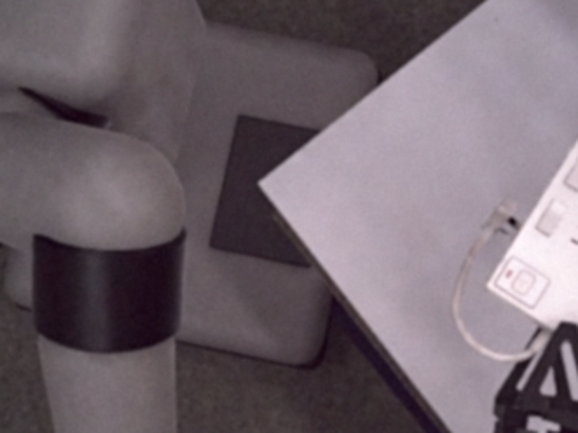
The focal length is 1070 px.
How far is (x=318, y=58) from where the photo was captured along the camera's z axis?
1577 mm

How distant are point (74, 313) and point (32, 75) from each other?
0.156m

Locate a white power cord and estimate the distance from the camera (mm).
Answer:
(493, 219), 1031 mm

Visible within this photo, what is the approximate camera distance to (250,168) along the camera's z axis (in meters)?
1.551

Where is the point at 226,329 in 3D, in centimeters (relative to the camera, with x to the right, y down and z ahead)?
(-8.9, 16.1, 153.0)

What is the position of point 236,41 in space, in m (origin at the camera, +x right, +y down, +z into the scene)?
(-0.077, -0.258, 1.586)

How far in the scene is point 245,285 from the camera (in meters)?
1.536

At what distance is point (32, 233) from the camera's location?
1.989 feet

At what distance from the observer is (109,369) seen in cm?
60.8

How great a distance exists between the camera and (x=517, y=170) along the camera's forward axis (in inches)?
44.38

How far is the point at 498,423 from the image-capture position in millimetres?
912

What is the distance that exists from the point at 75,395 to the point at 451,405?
57.0 centimetres

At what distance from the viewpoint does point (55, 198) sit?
58.6 centimetres
